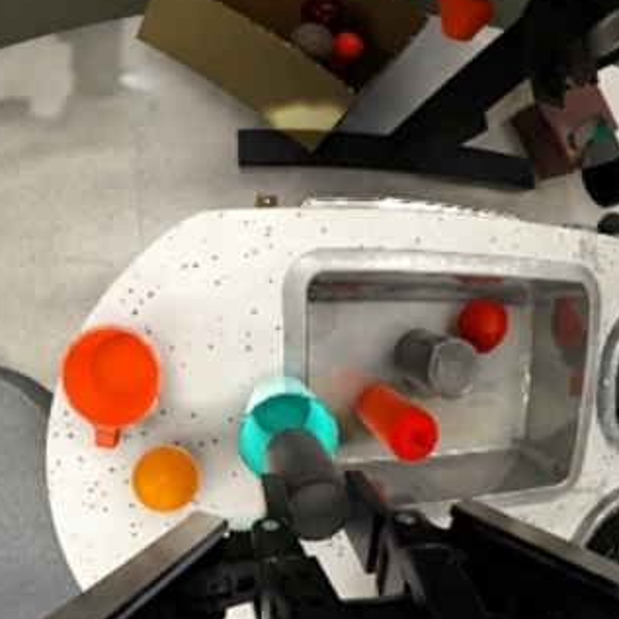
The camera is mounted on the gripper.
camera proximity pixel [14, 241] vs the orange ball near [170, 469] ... The orange ball near [170, 469]
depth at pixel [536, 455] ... 37 centimeters
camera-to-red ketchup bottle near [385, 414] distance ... 30 centimeters
